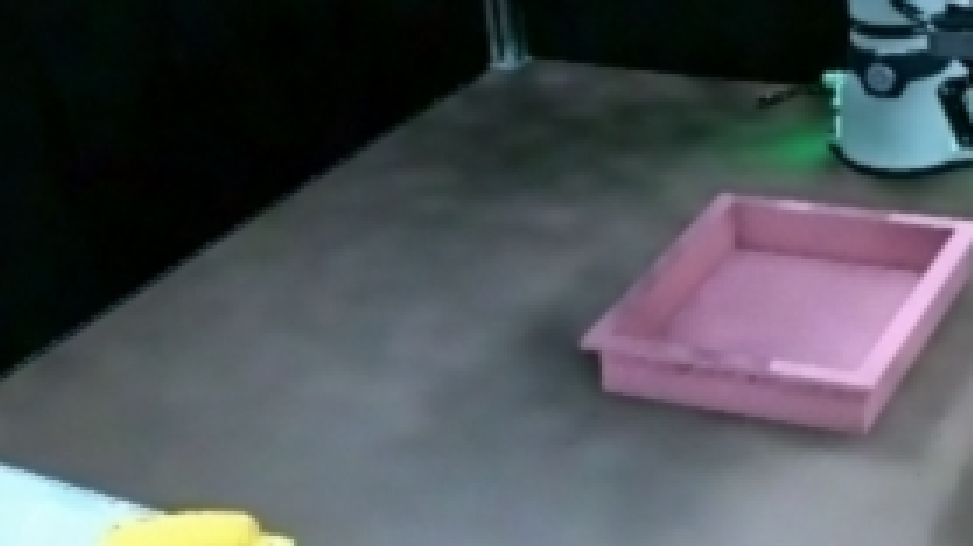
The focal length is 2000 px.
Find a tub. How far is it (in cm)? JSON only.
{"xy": [771, 316], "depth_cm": 205.9}
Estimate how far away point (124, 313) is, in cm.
225.1
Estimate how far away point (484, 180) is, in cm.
249.2
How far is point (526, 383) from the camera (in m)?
1.995
